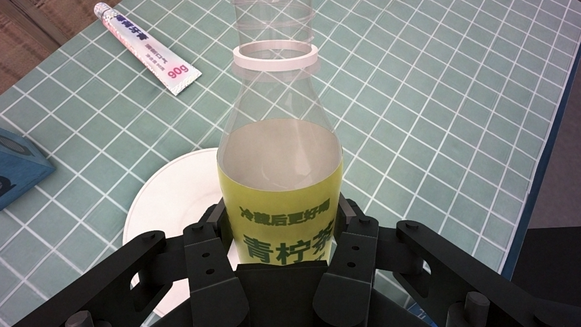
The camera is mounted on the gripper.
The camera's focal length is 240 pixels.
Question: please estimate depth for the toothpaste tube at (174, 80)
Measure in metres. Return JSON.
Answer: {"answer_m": 0.357}

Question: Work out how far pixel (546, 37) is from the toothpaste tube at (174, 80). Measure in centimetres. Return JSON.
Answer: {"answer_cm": 64.6}

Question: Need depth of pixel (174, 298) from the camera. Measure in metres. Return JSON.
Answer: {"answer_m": 0.268}

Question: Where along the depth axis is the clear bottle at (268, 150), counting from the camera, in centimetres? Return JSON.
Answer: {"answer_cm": 8.7}

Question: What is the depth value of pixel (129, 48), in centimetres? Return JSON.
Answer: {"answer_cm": 35.8}

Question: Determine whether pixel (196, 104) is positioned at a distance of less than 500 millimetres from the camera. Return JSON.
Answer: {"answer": true}

